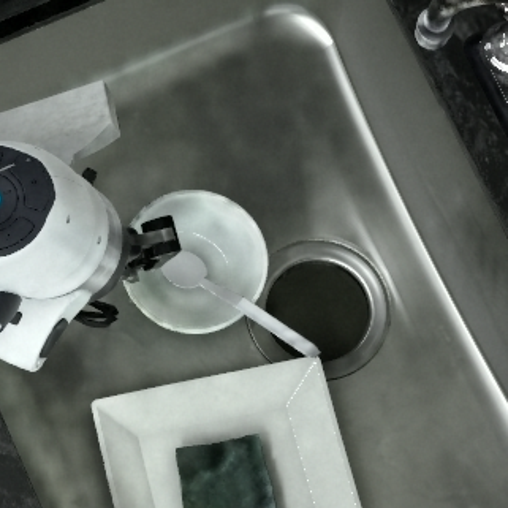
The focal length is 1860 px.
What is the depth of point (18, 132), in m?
1.276
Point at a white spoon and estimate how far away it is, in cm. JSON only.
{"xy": [192, 266], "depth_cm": 150.8}
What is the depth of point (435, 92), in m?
1.405
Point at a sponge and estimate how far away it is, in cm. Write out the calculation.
Pixel: (233, 496)
Opposite edges: (182, 503), (271, 487)
Size in pixels = sqrt((271 - 182)**2 + (503 - 487)**2) = 90 px
True size ~ 7.1 cm
Distance from the camera = focal length * true size / size in pixels = 1860 * 7.1 / 90 = 146.7 cm
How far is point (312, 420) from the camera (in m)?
1.475
